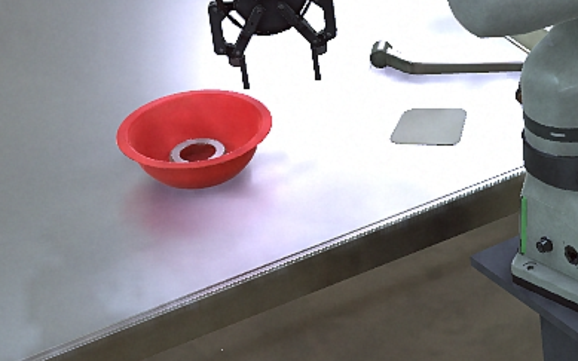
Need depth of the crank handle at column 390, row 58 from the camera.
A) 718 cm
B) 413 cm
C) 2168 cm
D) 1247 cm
B) 413 cm
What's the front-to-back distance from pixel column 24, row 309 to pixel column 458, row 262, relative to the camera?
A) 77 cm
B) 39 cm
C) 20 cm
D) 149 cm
D) 149 cm
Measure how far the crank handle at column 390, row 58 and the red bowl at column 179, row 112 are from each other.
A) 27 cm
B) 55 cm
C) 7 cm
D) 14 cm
A) 27 cm
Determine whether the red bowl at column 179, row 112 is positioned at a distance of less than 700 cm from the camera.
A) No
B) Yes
B) Yes
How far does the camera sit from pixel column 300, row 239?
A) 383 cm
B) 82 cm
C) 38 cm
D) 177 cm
A) 383 cm
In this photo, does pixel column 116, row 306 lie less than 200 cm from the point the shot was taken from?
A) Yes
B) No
B) No
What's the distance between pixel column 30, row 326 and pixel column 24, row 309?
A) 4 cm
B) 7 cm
A) 4 cm
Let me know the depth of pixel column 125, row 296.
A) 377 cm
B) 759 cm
A) 377 cm
